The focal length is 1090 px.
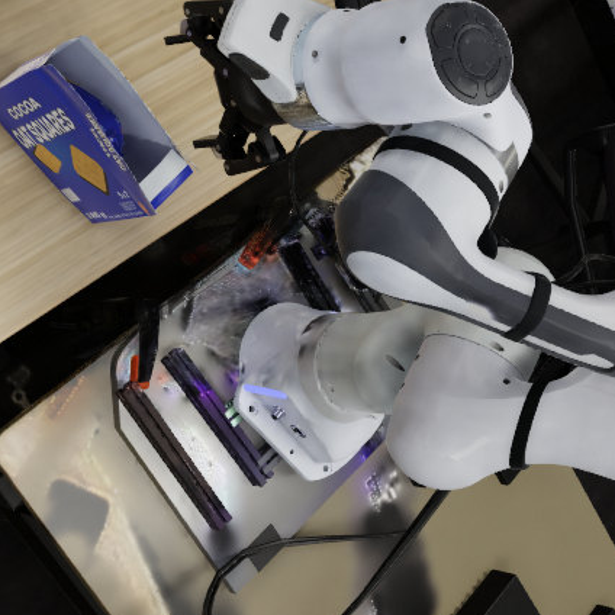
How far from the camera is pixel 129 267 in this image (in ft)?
7.07

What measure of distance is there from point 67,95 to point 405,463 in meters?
0.47

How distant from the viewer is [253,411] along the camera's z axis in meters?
1.31

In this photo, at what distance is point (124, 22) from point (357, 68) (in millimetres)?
558

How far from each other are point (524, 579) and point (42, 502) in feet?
2.51

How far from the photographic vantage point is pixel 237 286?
1.35 m

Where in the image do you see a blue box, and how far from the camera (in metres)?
(148, 182), 1.077 metres

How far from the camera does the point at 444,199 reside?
2.459 feet

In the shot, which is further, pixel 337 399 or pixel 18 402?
pixel 18 402

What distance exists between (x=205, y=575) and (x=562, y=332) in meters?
0.72

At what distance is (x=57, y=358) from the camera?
2067mm

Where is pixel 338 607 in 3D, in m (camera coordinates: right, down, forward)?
(0.041, 0.392, 1.445)

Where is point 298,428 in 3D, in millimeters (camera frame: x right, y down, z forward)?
(-11, 144, 1303)

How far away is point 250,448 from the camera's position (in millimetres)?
1329

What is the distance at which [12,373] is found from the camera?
2.02m

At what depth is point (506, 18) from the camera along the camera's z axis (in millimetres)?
2785

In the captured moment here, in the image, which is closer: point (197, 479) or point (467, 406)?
point (467, 406)

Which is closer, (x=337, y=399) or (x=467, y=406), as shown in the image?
(x=467, y=406)
